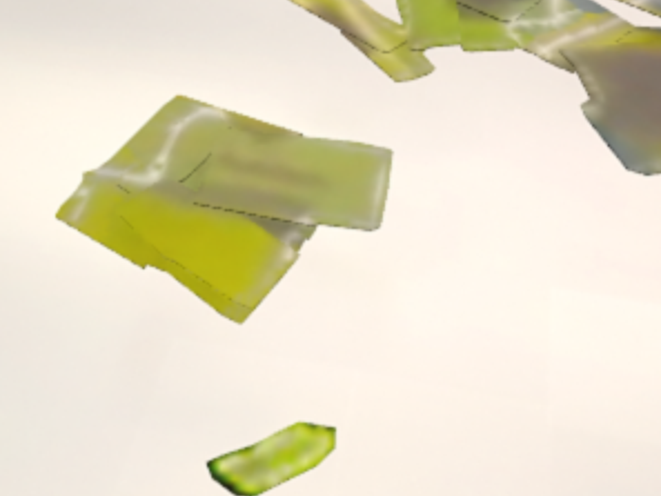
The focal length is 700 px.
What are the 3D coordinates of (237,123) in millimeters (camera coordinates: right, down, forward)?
(-19, -25, 139)

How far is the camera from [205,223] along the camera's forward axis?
4.74 inches

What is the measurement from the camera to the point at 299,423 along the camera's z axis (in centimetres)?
9.9

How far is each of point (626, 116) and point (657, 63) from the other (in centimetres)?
2.1

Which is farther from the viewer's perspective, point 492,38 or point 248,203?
point 492,38

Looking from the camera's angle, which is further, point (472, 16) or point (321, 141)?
point (472, 16)

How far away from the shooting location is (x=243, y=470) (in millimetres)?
95

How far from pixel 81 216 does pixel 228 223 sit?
2.7cm

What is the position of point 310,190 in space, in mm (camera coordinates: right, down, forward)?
(-4, -10, 124)

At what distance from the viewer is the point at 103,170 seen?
0.132 meters

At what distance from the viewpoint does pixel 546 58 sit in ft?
0.491

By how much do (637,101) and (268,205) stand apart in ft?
0.248

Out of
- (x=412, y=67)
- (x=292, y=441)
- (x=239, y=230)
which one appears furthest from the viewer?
(x=412, y=67)

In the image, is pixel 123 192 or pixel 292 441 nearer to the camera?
pixel 292 441

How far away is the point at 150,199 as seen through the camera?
0.125 meters

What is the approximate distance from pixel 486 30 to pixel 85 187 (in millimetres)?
91

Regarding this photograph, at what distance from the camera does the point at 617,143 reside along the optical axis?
0.422ft

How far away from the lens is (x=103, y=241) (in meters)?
0.121

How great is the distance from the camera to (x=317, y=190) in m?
0.124

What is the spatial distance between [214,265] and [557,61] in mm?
87

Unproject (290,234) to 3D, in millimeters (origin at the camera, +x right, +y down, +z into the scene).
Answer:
(-7, -2, 122)

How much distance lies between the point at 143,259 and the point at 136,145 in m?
0.028

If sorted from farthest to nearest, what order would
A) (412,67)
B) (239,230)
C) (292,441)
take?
1. (412,67)
2. (239,230)
3. (292,441)
